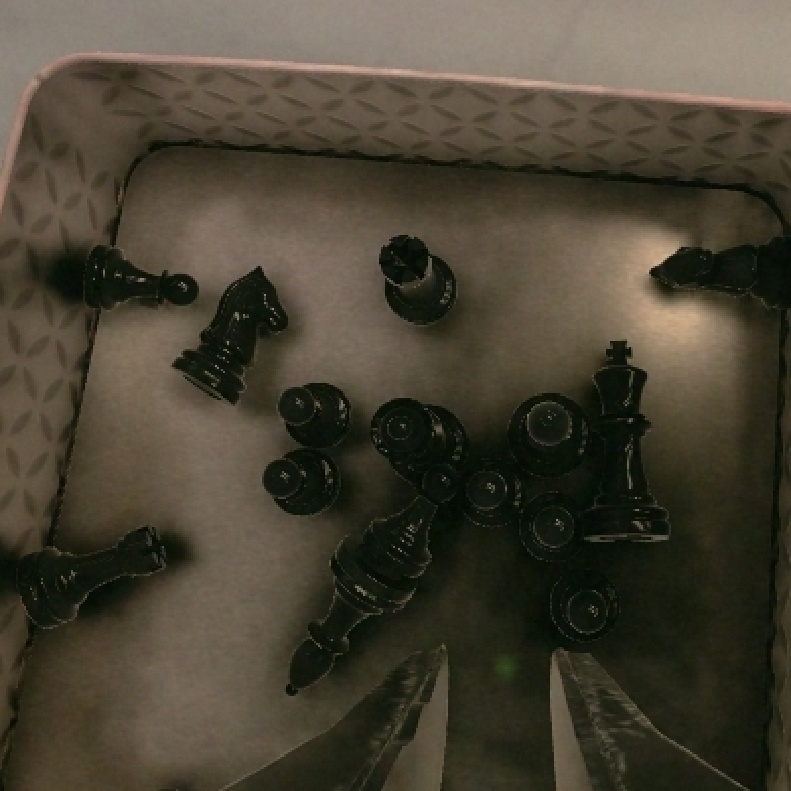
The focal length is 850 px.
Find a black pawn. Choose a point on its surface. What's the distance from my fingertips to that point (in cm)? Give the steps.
Where the fingertips would meet: at (497, 643), depth ≈ 11.9 cm
Black pawn: at (313, 412), depth ≈ 18.7 cm
Forward = object depth - fingertip depth = 18.7 - 11.9 = 6.8 cm
Right of the fingertips ≈ -4.2 cm
Down from the fingertips ≈ -2.8 cm
Total distance = sqrt(forward^2 + right^2 + down^2) = sqrt(6.8^2 + (-4.2)^2 + (-2.8)^2) = 8.5 cm
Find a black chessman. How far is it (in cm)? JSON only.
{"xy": [743, 276], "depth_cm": 19.5}
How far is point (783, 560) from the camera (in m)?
0.189
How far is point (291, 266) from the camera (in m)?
0.216
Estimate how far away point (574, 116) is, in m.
0.187
